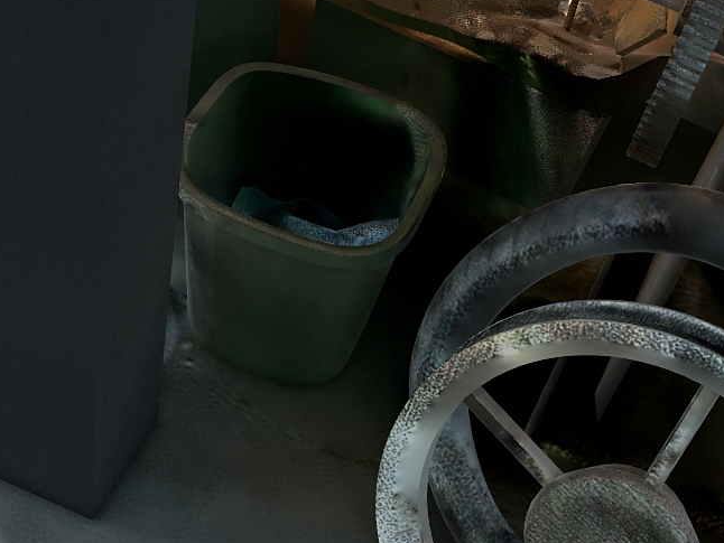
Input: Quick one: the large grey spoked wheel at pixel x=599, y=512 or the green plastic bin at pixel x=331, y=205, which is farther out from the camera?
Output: The green plastic bin
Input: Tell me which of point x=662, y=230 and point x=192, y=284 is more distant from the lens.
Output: Point x=192, y=284
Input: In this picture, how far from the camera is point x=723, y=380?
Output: 0.95 m
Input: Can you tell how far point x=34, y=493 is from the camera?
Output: 1.23 m
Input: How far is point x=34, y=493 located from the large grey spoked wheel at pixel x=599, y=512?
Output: 0.57 m
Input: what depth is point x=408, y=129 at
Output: 1.33 m
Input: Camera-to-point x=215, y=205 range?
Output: 1.18 m
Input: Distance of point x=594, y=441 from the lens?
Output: 1.28 m
